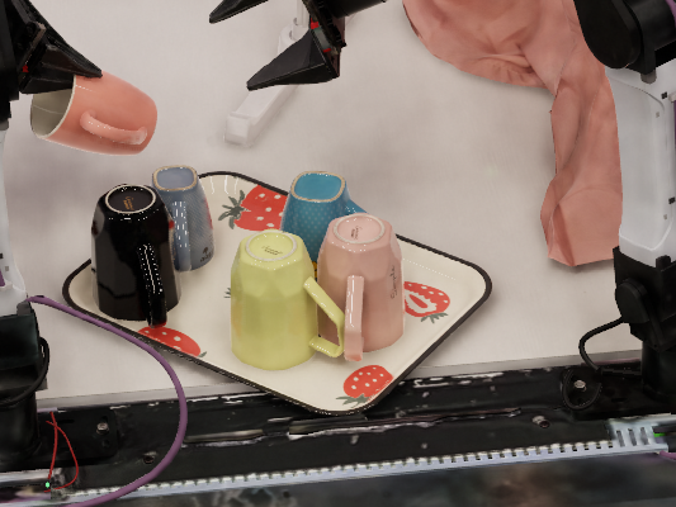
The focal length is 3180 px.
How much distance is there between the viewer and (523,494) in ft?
9.175

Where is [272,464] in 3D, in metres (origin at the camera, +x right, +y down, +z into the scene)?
(-0.059, 0.188, 2.836)

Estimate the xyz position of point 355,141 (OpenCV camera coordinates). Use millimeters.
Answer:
(18, -115, 3249)

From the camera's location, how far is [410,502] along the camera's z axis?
2791mm

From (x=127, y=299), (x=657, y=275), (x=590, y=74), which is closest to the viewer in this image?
(x=657, y=275)

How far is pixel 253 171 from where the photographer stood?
3209mm

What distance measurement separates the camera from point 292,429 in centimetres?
286.6

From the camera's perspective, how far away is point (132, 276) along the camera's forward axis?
9.759 ft

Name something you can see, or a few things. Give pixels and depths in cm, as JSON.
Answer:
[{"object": "yellow green mug", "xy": [277, 256], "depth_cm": 289.9}, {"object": "black mug", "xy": [140, 294], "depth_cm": 298.7}, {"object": "light pink mug", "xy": [365, 245], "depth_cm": 290.8}, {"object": "coral pink mug", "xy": [117, 122], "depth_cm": 306.0}]

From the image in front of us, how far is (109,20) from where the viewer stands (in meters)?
3.444

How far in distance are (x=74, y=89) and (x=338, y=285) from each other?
331mm

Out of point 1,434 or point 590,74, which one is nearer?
point 1,434

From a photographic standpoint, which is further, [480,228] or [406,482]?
[480,228]

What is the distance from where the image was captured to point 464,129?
3.263m

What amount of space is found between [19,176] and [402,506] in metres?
0.640

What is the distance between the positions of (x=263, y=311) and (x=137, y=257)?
14.2 cm

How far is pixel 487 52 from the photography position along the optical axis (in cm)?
337.0

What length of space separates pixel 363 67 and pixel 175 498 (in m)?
0.715
